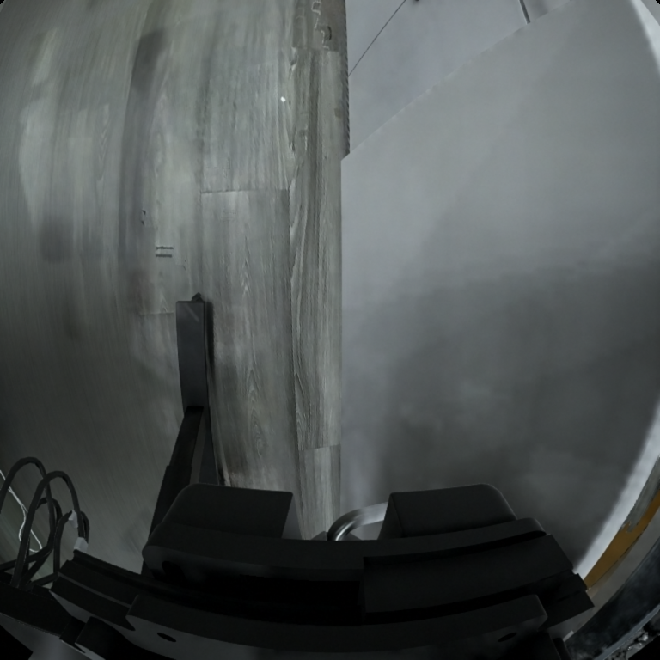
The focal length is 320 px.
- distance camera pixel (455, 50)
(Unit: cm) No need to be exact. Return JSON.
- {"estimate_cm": 27}
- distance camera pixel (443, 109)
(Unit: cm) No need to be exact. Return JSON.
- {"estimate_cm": 7}
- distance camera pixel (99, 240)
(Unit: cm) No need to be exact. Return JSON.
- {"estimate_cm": 66}
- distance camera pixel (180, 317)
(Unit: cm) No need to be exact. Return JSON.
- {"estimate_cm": 69}
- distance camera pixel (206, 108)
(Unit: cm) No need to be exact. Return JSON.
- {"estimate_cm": 65}
